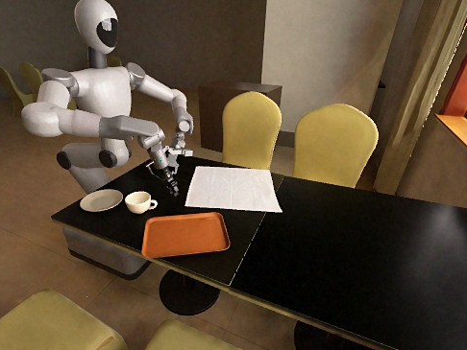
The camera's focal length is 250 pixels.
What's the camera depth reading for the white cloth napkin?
about 132.6 cm
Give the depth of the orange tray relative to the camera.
about 94.3 cm
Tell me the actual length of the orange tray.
about 30.8 cm
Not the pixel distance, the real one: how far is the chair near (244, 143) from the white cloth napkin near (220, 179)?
about 68.6 cm
